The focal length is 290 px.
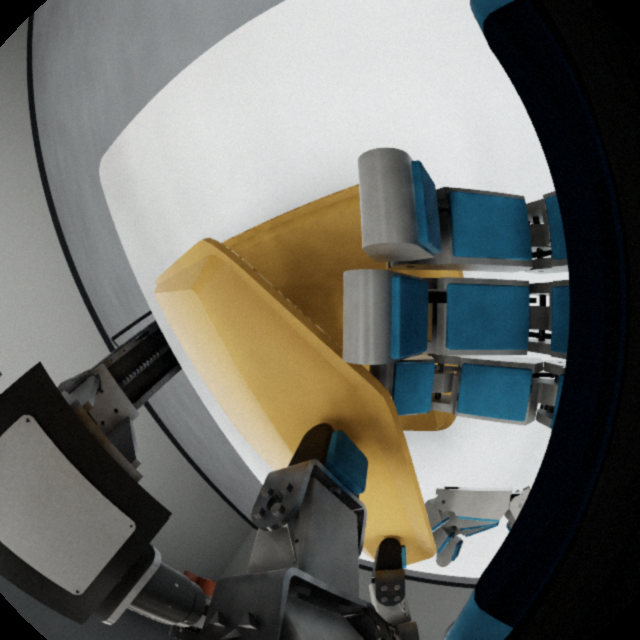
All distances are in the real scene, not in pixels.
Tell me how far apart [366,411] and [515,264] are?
7.7 cm

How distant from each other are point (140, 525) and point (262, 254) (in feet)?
1.417

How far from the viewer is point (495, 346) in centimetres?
8.5

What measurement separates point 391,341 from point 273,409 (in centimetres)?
6.8

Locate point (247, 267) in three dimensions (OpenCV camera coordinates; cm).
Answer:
(-2.4, -1.7, 9.2)

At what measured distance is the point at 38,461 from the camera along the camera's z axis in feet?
0.671

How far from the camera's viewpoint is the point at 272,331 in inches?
4.05

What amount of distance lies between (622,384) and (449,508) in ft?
0.557

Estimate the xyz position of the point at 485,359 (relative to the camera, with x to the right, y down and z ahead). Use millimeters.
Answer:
(69, 17, 107)

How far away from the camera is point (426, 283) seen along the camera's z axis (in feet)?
0.274

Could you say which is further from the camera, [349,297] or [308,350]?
[308,350]

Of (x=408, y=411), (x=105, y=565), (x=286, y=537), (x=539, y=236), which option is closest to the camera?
(x=286, y=537)

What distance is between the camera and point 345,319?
0.076 metres

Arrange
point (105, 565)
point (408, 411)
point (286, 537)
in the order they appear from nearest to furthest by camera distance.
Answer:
point (286, 537) → point (408, 411) → point (105, 565)

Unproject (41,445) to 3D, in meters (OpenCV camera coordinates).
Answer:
(-0.345, 0.155, 0.215)

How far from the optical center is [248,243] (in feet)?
1.010

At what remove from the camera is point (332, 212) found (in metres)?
0.247

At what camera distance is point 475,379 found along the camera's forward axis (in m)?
0.107

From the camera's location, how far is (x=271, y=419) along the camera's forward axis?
4.84 inches

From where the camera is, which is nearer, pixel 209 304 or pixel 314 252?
pixel 209 304

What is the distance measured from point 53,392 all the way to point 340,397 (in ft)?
1.242
